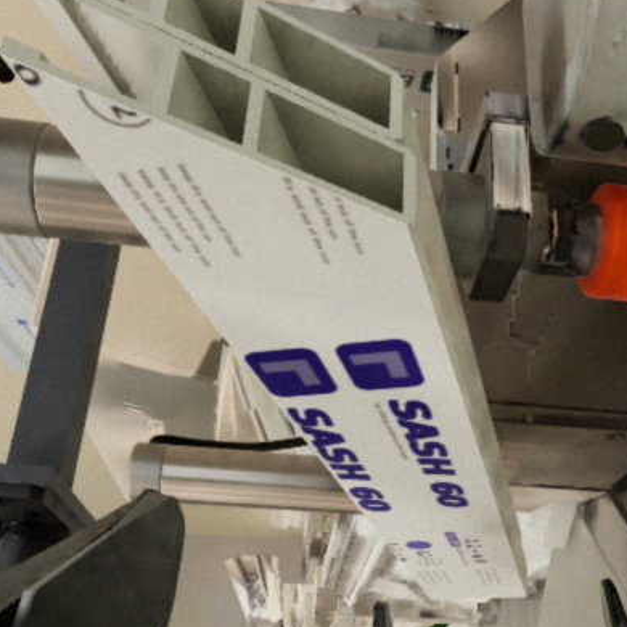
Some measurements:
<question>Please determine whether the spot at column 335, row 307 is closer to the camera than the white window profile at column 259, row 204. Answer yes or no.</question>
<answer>No.</answer>
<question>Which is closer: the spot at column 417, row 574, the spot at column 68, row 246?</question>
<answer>The spot at column 417, row 574.</answer>
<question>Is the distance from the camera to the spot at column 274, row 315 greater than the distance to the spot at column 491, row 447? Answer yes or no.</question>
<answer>No.</answer>
